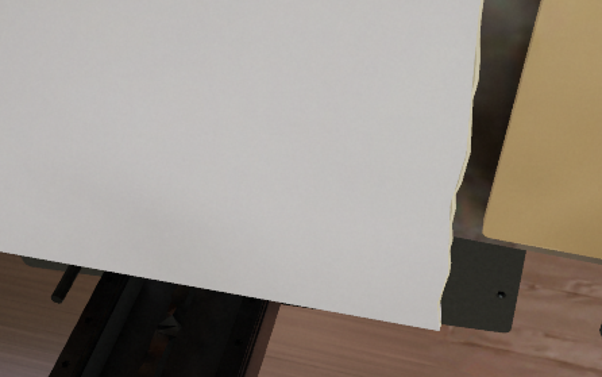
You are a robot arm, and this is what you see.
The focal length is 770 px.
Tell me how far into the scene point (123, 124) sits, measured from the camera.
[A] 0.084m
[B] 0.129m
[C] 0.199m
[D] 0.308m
B
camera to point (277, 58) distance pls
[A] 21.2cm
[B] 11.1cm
B
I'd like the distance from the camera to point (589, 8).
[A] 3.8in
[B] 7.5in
A
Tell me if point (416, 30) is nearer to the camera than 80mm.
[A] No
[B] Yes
A
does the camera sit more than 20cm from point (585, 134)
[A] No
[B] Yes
A
